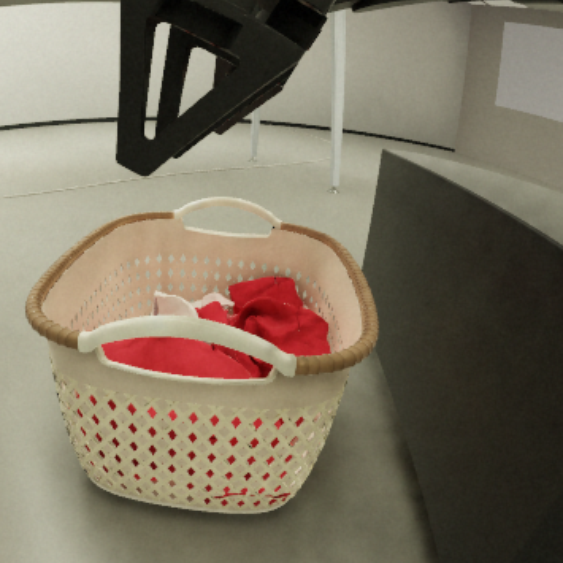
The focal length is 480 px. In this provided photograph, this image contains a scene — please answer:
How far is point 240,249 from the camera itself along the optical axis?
514 mm

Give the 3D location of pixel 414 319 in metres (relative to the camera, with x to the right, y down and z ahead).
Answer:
(0.120, 0.030, 0.422)

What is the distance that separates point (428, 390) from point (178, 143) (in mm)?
278

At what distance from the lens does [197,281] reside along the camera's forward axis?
0.522 metres

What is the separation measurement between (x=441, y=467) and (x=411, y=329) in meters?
0.144

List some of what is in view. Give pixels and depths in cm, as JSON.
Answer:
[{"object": "laundry basket", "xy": [80, 264], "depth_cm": 37.0}]

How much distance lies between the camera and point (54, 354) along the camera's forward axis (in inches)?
10.45

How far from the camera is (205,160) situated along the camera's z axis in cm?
206.1

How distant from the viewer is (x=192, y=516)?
0.314 m

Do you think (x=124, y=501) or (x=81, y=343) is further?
(x=124, y=501)

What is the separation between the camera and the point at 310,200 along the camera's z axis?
1.454 m

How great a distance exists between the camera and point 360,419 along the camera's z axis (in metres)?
0.461

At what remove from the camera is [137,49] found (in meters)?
0.155

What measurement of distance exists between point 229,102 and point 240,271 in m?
0.362

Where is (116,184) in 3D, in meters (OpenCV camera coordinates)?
(-0.497, -0.316, 1.421)

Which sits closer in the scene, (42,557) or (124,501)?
(42,557)

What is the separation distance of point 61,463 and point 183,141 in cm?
29.4

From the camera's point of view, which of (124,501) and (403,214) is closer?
(124,501)
